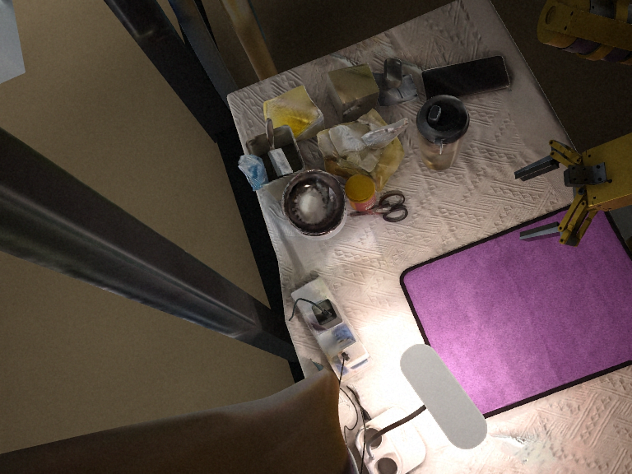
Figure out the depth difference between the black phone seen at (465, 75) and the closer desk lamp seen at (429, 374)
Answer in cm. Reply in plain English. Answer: In this image, the black phone seen at (465, 75) is behind the desk lamp seen at (429, 374) by roughly 38.3 centimeters.
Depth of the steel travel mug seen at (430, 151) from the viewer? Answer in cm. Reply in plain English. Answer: Along the camera's viewing axis, the steel travel mug seen at (430, 151) is 98.6 centimeters out.
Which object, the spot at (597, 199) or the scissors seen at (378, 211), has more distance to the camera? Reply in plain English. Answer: Given the spot at (597, 199) and the scissors seen at (378, 211), the farther one from the lens is the scissors seen at (378, 211).
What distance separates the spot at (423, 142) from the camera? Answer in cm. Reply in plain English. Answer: The distance between the camera and the spot at (423, 142) comes out to 97.0 centimeters.
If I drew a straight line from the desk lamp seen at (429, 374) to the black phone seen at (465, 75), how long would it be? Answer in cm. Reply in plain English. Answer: The vector from the desk lamp seen at (429, 374) to the black phone seen at (465, 75) has a length of 66.1 centimeters.
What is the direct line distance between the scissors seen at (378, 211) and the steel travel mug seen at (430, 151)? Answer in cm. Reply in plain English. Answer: distance from the scissors seen at (378, 211) to the steel travel mug seen at (430, 151) is roughly 15.8 centimeters
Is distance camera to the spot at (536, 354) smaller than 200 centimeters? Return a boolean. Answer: true
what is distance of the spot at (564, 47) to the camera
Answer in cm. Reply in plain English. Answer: Seen from the camera, the spot at (564, 47) lies at a depth of 76.8 centimeters.
